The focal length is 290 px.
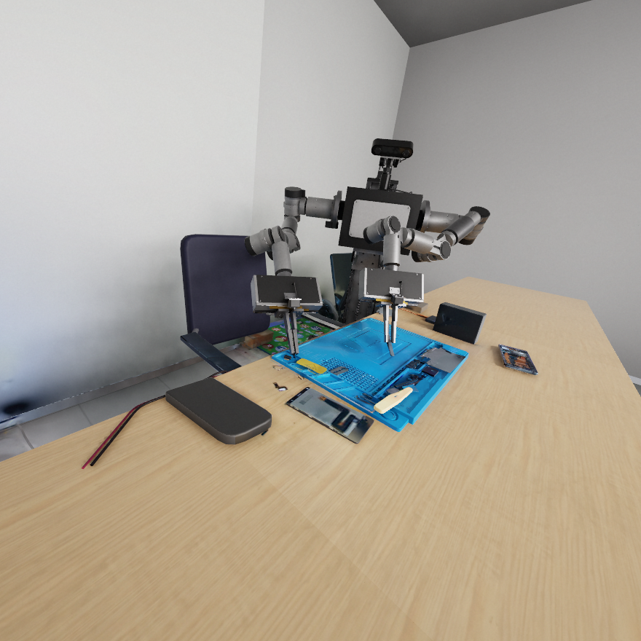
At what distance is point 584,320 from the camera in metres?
1.370

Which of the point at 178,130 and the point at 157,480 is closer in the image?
the point at 157,480

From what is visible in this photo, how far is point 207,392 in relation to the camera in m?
0.461

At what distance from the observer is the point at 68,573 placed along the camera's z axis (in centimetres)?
23.7

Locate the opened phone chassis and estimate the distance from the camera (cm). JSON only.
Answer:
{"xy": [518, 358], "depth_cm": 82.8}

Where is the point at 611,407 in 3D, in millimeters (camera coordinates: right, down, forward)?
(605, 178, 658)

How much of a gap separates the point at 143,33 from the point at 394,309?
1.590 metres

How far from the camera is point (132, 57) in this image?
44.41 inches

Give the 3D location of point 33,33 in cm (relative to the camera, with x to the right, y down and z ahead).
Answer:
(-101.2, -101.4, 88.8)

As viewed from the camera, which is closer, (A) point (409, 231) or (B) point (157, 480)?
(B) point (157, 480)

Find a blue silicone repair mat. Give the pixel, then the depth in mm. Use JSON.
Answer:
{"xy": [369, 350], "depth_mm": 735}

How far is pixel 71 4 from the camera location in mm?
936

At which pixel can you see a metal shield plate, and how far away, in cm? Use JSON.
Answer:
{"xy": [454, 360], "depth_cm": 72.6}

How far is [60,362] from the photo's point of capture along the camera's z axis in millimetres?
1279

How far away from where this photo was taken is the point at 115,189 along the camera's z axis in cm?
123.1

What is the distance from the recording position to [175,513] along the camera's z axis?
11.70 inches

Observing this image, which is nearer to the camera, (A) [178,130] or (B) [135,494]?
(B) [135,494]

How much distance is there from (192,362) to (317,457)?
1.728 meters

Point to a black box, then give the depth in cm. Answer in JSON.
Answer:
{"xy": [448, 324], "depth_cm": 92.2}

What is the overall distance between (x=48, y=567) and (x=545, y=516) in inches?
20.59

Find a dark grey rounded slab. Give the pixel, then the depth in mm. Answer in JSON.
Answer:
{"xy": [220, 410], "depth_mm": 426}

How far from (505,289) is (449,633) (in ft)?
6.541
